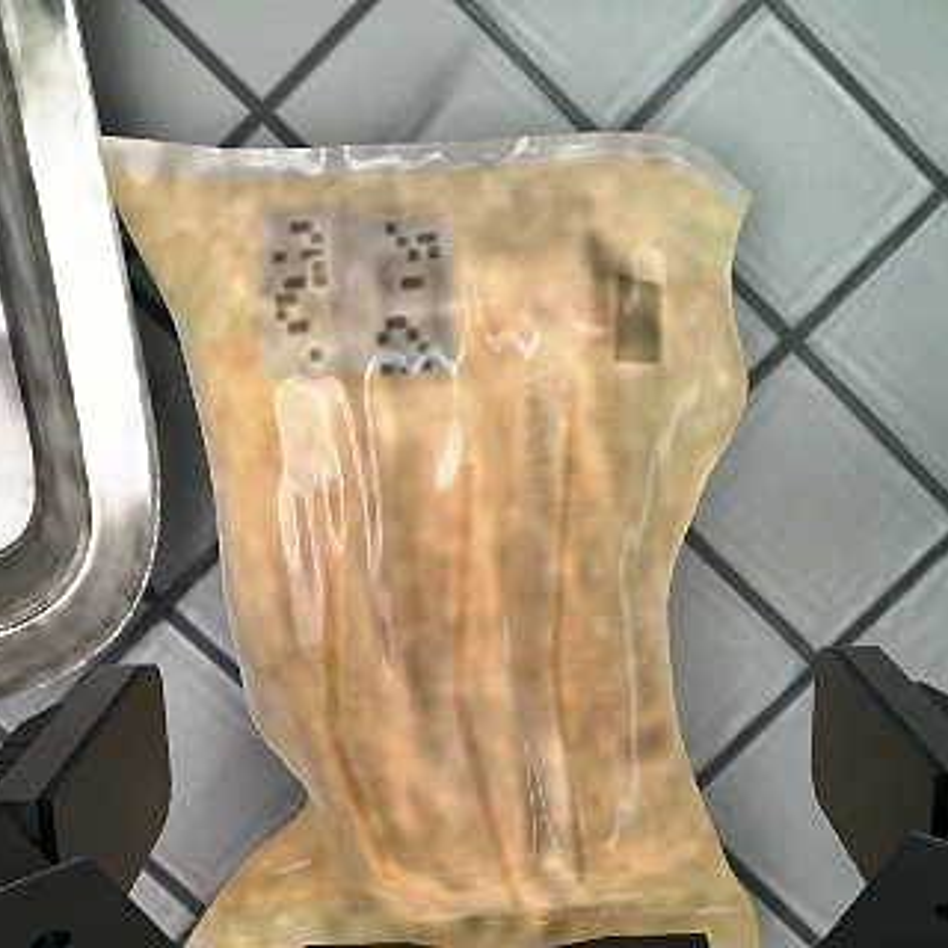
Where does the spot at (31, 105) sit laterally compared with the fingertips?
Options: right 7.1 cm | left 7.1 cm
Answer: left 7.1 cm
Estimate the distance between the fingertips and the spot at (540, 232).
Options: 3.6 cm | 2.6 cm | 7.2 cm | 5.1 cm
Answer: 7.2 cm
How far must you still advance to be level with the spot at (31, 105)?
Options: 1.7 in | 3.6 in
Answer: 1.7 in
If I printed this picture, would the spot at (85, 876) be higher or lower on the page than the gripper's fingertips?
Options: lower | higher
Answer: lower
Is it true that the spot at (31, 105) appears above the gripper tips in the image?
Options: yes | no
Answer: yes
